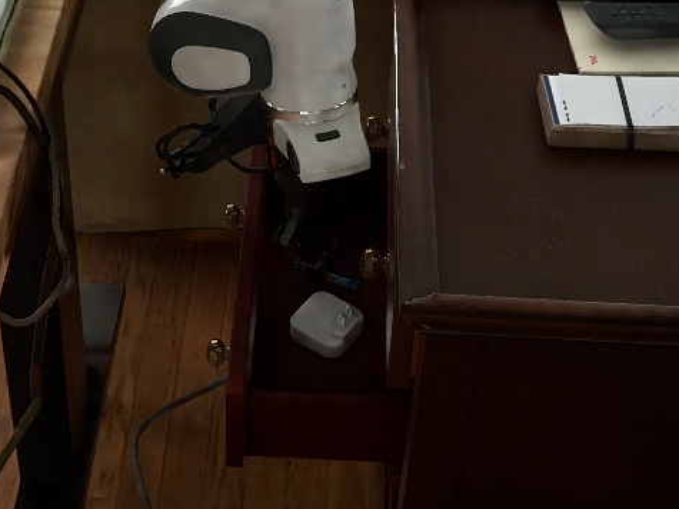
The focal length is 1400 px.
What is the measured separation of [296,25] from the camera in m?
1.18

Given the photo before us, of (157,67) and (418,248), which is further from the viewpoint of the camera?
(157,67)

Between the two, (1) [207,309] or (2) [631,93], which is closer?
(2) [631,93]

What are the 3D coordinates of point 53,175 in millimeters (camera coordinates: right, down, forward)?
(-226, -63, 1107)

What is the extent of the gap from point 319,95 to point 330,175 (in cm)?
7.1

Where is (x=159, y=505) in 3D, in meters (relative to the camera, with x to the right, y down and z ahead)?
(-0.222, 0.309, 1.729)

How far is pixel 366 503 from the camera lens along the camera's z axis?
174.9 centimetres

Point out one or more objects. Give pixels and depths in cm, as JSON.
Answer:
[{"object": "white power adapter", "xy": [320, 328], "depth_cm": 135.5}, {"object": "black remote control", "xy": [652, 19], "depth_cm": 131.1}]

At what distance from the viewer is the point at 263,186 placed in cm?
141.3

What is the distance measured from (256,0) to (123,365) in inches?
32.75

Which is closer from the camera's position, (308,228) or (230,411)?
(230,411)

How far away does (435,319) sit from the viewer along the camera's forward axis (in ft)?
3.41

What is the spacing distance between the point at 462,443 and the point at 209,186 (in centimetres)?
85.7

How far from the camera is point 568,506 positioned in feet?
4.07

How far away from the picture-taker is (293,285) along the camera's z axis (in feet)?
4.67

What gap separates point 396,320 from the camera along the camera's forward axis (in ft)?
3.71

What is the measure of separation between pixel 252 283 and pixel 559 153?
0.996ft

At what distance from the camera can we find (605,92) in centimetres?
123.9
